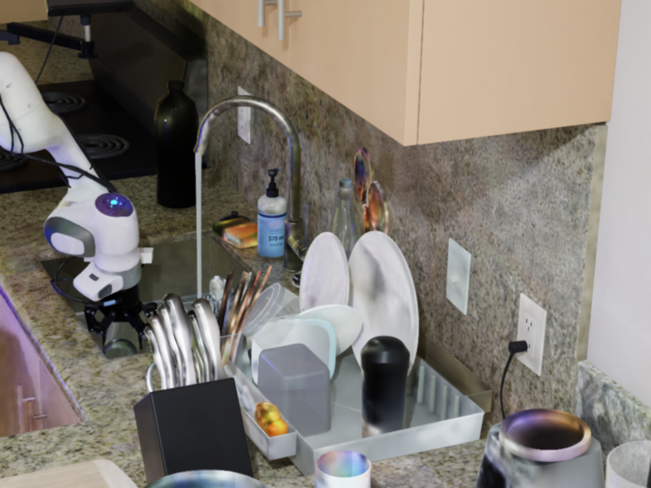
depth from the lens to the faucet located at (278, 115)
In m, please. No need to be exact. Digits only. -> 3.1
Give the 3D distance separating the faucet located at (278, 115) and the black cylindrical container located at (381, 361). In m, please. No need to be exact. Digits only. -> 0.9
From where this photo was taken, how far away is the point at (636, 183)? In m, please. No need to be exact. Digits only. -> 2.2
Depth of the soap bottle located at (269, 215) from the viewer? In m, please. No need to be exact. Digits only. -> 3.2
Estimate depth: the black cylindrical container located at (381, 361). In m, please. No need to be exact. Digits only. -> 2.4
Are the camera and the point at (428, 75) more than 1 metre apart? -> yes
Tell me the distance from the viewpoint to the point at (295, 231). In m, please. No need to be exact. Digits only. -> 3.2
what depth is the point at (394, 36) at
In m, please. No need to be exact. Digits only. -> 2.1
